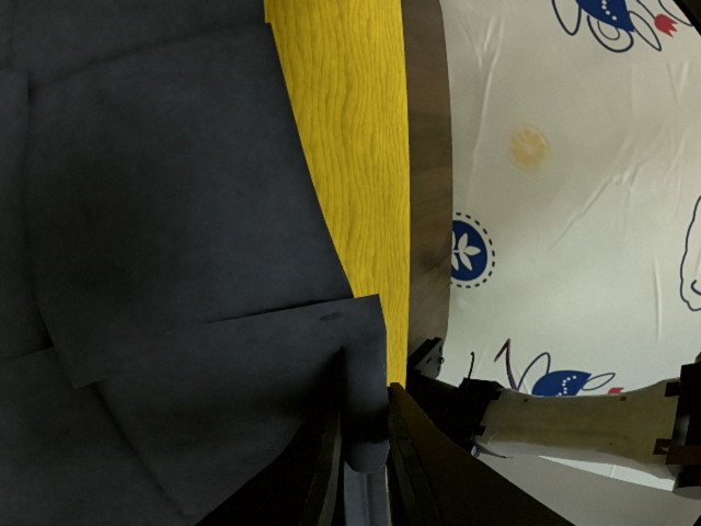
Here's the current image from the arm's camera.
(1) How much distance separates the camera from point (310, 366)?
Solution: Depth: 0.083 m.
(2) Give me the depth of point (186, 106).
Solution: Close to 0.068 m.
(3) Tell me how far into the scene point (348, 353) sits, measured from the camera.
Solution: Approximately 0.080 m.
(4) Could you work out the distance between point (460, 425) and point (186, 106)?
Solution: Somewhere around 0.349 m.
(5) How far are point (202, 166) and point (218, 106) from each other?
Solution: Around 0.016 m, point to point.
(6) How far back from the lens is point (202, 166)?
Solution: It's roughly 0.071 m from the lens.
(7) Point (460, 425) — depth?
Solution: Depth: 0.304 m.
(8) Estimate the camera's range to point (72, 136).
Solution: Roughly 0.055 m from the viewpoint.
